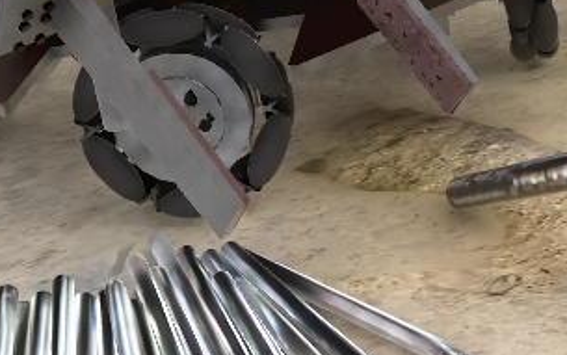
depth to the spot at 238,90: 970 mm
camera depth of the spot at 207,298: 878 mm
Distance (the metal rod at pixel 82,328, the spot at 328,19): 265 mm
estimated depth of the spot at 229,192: 471 mm
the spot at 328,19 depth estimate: 966 mm
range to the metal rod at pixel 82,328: 829 mm
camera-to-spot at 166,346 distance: 814 mm
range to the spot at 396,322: 810 mm
